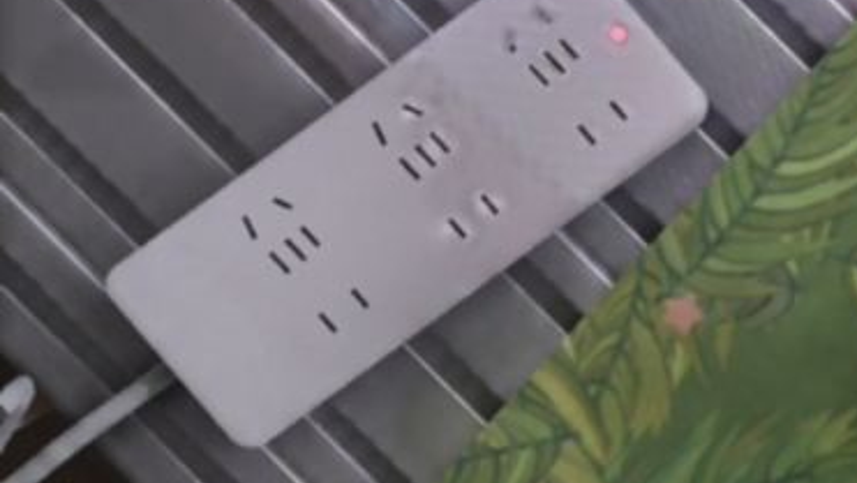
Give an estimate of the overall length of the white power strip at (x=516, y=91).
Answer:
Approx. 19 centimetres.
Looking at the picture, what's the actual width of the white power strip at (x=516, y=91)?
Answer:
Approx. 7 centimetres.
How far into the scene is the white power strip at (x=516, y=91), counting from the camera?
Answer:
Approx. 163 centimetres.
